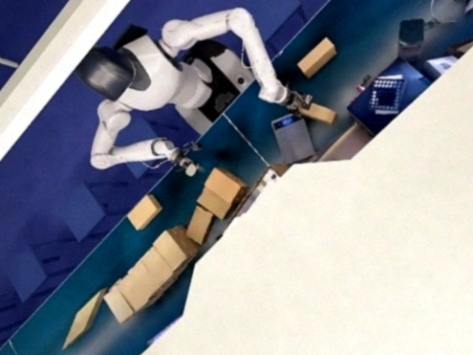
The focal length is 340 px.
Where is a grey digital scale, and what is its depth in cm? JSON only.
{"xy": [292, 132], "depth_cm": 181.7}
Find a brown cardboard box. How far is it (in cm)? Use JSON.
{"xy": [222, 182], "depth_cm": 182.0}
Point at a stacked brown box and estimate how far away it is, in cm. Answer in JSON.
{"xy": [161, 272], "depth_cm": 184.7}
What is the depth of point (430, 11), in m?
1.66
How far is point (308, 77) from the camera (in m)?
1.80
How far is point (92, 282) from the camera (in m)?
2.19
